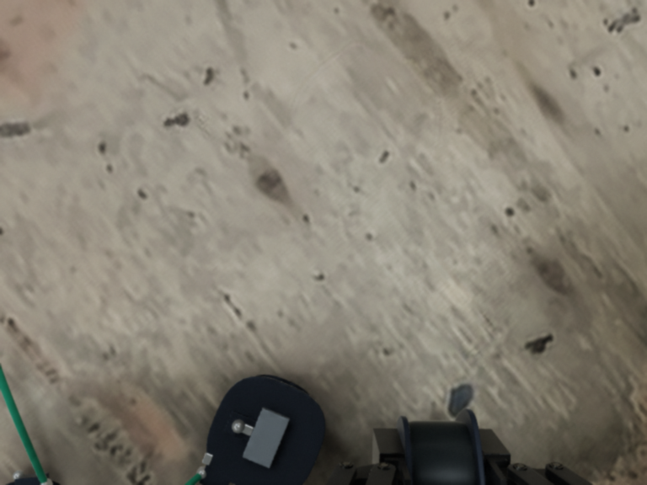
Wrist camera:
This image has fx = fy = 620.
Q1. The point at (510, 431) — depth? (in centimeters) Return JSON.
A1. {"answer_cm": 22.0}

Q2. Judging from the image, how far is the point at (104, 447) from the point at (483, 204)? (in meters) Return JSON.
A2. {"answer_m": 0.159}

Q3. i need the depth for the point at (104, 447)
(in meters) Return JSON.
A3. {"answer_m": 0.216}

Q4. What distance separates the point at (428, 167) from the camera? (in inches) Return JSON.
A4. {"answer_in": 8.9}

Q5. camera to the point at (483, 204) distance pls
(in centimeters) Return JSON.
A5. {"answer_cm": 22.5}

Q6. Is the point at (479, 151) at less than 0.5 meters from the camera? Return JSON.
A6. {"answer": true}

